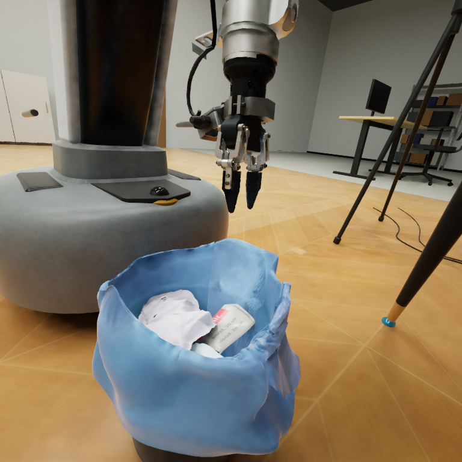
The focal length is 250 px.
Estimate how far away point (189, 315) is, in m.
0.350
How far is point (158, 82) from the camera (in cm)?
58.2
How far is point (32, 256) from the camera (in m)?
0.406
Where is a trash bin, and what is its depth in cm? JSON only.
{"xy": [190, 391], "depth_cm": 21.0}
